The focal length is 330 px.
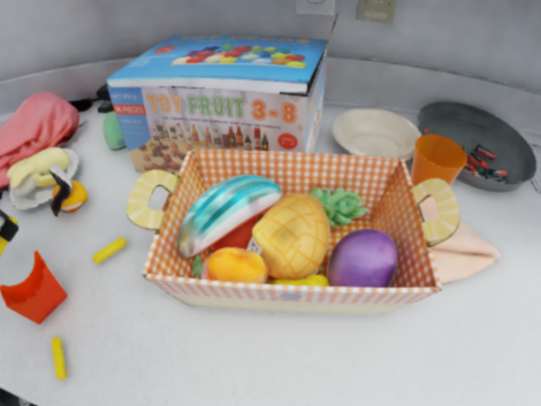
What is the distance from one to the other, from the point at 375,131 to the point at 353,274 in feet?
1.169

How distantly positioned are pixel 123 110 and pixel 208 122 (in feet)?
0.447

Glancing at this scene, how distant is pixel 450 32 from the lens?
513mm

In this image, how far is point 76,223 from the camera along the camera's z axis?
1.501 ft

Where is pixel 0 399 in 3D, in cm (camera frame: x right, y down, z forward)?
(-41.2, 27.8, 31.6)

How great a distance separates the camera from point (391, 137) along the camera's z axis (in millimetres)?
565

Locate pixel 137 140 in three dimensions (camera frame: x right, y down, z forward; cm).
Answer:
(-20.3, -9.4, 47.4)

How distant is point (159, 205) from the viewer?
0.476 metres

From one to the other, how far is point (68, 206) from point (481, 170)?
682 mm

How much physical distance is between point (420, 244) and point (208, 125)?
295mm

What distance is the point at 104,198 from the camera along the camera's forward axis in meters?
0.491

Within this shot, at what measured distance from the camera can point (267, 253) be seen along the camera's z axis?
0.330m

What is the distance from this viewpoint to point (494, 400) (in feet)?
0.847

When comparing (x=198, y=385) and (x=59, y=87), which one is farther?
(x=59, y=87)

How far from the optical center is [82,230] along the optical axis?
1.469 ft

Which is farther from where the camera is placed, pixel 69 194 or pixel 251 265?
pixel 69 194

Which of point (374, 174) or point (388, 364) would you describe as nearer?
point (388, 364)
